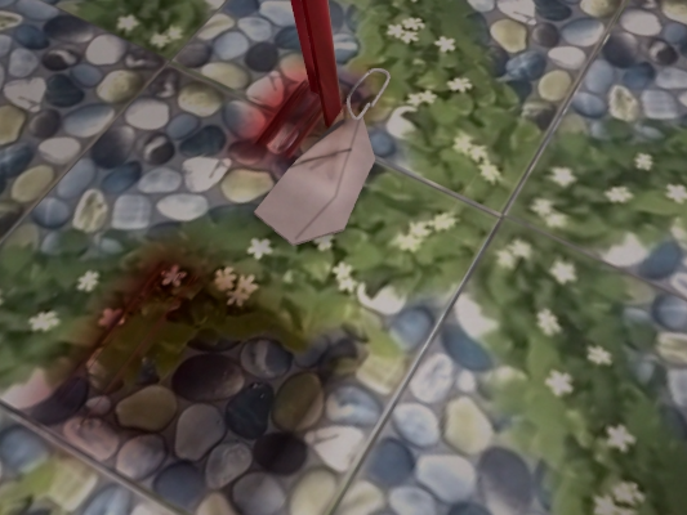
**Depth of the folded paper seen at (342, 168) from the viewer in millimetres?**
900 millimeters

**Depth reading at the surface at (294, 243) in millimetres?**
855 millimeters

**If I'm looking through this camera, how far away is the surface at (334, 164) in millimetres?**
900 millimeters

